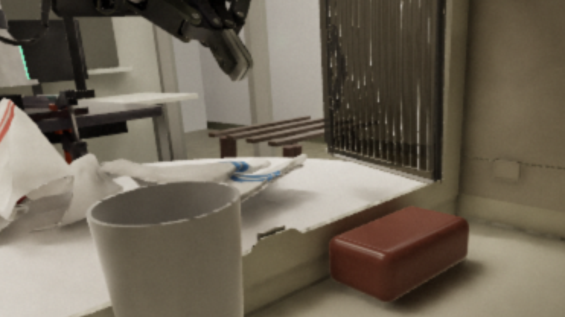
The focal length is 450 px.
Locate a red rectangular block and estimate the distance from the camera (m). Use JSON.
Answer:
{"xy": [410, 258], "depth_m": 0.290}

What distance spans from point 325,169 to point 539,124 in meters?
0.35

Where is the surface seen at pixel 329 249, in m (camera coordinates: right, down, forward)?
(0.033, 0.064, 0.314)

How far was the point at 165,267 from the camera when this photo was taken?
0.17 metres

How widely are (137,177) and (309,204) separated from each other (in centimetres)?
20.0

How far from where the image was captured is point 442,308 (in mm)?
282

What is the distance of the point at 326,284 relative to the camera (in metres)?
0.32

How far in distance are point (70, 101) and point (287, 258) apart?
61.3cm

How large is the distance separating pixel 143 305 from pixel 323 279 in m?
0.18

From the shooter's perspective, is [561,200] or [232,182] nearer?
[561,200]

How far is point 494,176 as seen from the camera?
1.330 feet

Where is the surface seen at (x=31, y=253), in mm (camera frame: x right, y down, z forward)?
(-246, 94, 427)

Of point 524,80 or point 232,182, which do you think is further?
point 232,182

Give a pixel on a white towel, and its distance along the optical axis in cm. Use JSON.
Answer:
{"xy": [31, 172], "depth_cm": 44.1}

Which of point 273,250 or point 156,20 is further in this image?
point 156,20

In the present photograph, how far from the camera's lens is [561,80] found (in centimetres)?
35.8

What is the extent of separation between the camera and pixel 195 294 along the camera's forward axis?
176 mm

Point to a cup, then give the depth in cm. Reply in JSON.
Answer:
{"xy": [146, 256], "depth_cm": 16.7}

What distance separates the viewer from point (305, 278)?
31.8 cm

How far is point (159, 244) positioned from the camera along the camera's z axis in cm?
16.6
